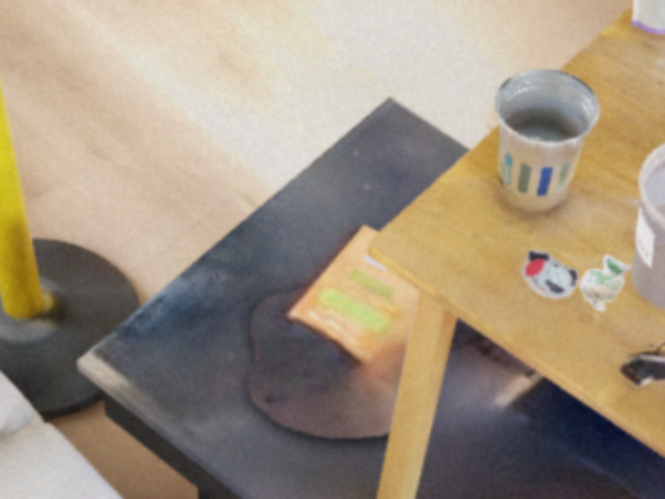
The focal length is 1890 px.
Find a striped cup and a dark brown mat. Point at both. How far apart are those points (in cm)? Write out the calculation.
Striped cup: at (553, 166), depth ≈ 181.0 cm
Dark brown mat: at (343, 357), depth ≈ 242.9 cm
Offset across the image ≈ 23.5 cm
Depth offset = 242.9 - 181.0 = 61.9 cm
Straight-line distance = √(offset across the image² + depth offset²) = √(23.5² + 61.9²) = 66.2 cm
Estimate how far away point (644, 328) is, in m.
1.795
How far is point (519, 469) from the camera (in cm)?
233.6
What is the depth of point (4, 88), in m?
3.291
